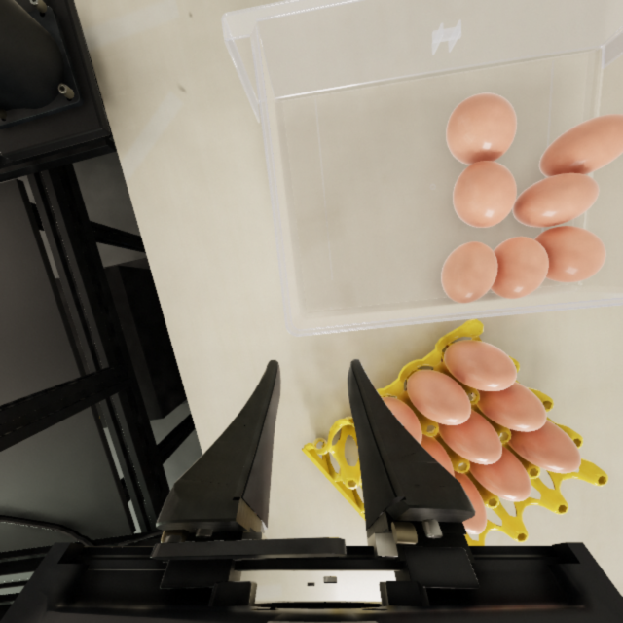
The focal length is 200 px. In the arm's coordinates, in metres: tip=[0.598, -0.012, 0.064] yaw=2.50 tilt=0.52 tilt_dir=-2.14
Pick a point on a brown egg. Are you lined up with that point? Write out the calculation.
Brown egg: pixel (478, 274)
Spot straight below the gripper: (316, 333)
Gap right in the picture ≈ 0.143 m
Gap up in the picture ≈ 0.064 m
Picture right, in the arm's axes = (cos(yaw), sin(yaw)) = (cos(2.50), sin(2.50)) = (-0.801, 0.598)
Picture up, in the arm's axes = (-sin(yaw), cos(yaw)) = (-0.598, -0.801)
Move = gap right × picture right + gap up × picture up = 0.143 × (-0.801, 0.598) + 0.064 × (-0.598, -0.801) = (-0.153, 0.034) m
Goal = tip + move = (0.598, -0.012) + (-0.153, 0.034) = (0.445, 0.022) m
Distance to move = √((-0.153)² + 0.034²) = 0.157 m
Lined up (within 0.02 m)? 0.157 ≥ 0.02, so no
